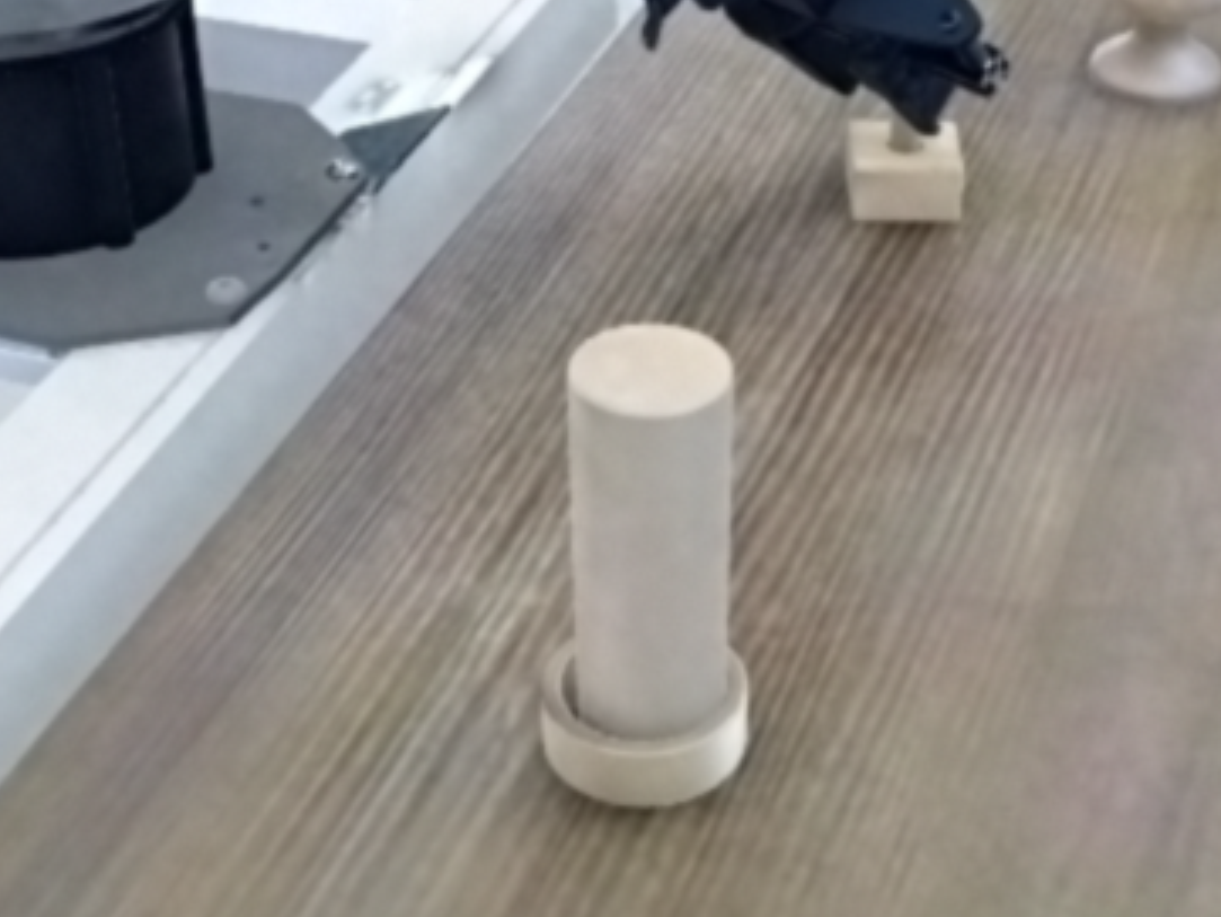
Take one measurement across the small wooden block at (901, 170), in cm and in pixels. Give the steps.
Real span ~ 3.2 cm
Edges: (845, 170), (963, 170)
Span in pixels = 963 - 845 = 118 px
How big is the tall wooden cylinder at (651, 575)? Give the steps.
Real span ~ 8.2 cm
Edges: (651, 324), (651, 741)
Span in pixels = 741 - 324 = 417 px
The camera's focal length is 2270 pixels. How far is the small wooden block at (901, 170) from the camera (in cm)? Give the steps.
Depth = focal length * real span / span in pixels = 2270 * 3.2 / 118 = 61.6 cm
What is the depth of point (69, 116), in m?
0.57
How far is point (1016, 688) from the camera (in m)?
0.47
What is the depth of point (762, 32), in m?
0.56
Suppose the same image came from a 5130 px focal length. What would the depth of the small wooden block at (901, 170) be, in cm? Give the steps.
Depth = focal length * real span / span in pixels = 5130 * 3.2 / 118 = 139.1 cm
